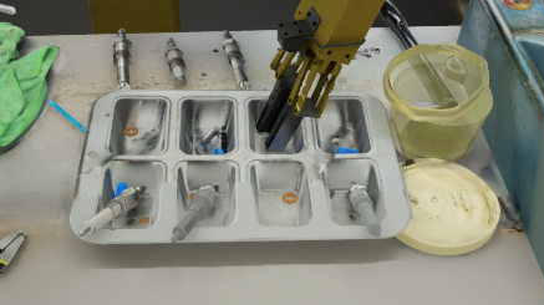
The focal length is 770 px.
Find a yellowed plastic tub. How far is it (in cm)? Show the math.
Location: (446, 102)
Edge pixels: (391, 110), (491, 95)
Size in the image = √((491 - 391)² + (110 - 95)²) = 101 px
Physical size ≈ 11.7 cm
Depth = focal length × physical size / size in the image = 770 × 11.7 / 101 = 89.2 cm
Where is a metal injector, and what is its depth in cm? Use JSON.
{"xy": [192, 218], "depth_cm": 75.9}
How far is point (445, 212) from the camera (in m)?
0.852
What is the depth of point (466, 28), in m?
1.028
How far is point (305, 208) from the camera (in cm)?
82.5
